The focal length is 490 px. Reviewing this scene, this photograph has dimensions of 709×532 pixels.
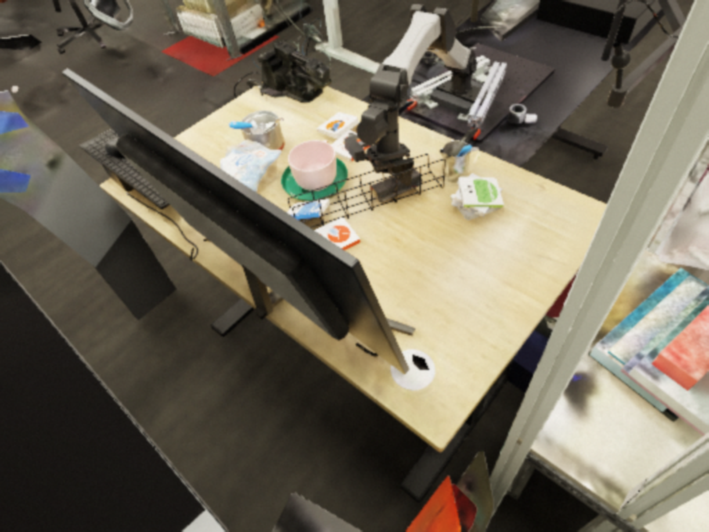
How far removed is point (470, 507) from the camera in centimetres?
101.5

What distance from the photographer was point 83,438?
1010mm

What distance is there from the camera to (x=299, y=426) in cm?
172.0

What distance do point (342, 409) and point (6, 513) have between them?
1.020m

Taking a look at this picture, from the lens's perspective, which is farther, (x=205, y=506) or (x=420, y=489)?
(x=420, y=489)

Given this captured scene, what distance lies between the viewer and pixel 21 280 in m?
2.267

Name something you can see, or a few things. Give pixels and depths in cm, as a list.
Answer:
- book (615, 367): 97.2 cm
- pink cup (317, 171): 126.6 cm
- black computer monitor (182, 179): 82.5 cm

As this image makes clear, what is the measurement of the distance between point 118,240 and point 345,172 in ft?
3.142

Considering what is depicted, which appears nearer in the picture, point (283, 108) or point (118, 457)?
point (118, 457)

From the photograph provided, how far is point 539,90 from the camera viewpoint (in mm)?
1611

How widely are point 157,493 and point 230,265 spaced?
52.1 centimetres

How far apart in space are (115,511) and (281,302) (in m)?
0.511

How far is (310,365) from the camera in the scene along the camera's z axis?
1.862 m

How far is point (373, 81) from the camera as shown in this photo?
1105mm

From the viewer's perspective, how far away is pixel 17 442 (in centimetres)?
101.8

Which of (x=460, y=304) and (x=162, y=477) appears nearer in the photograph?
(x=162, y=477)

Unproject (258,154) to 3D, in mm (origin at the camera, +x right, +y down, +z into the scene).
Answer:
(-266, -308, 1361)

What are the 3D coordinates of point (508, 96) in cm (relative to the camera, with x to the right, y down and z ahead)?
(49.7, -54.6, 158.5)
